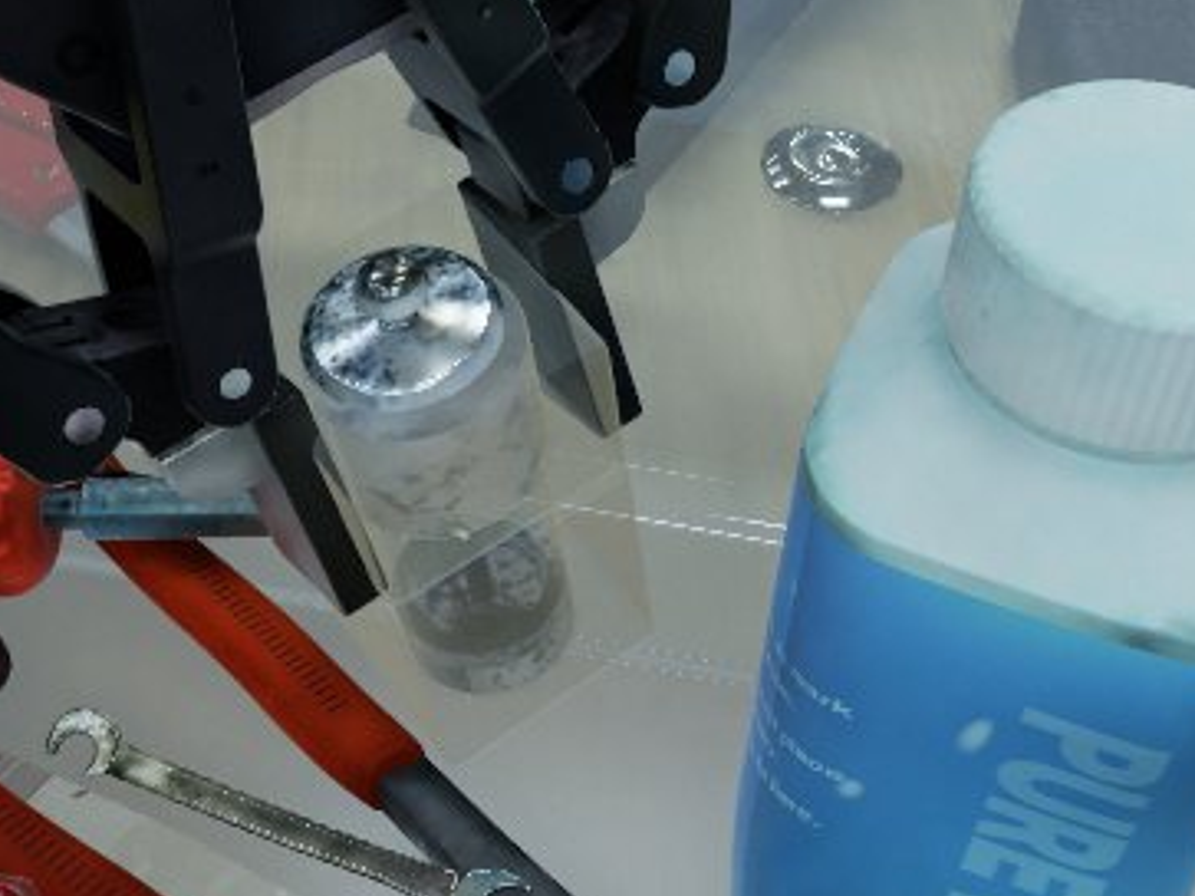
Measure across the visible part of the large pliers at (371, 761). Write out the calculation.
True size ≈ 1.3 cm
Edges: (345, 789), (404, 728)
Size in the image = √((404 - 345)² + (789 - 728)²) = 85 px
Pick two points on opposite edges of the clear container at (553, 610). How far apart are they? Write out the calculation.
True size ≈ 4.4 cm
Edges: (388, 686), (645, 569)
Size in the image = √((645 - 388)² + (686 - 569)²) = 282 px
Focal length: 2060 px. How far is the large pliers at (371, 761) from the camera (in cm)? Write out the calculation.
Depth = focal length · true size / size in the image = 2060 · 1.3 / 85 = 31.5 cm
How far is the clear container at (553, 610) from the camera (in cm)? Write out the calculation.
Depth = focal length · true size / size in the image = 2060 · 4.4 / 282 = 32.1 cm
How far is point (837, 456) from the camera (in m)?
0.22
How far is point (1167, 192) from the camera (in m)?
0.21
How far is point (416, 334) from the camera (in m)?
0.26
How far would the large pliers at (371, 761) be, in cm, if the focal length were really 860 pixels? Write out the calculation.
Depth = focal length · true size / size in the image = 860 · 1.3 / 85 = 13.2 cm
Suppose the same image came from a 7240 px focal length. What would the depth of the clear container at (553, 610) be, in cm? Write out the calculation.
Depth = focal length · true size / size in the image = 7240 · 4.4 / 282 = 113.0 cm
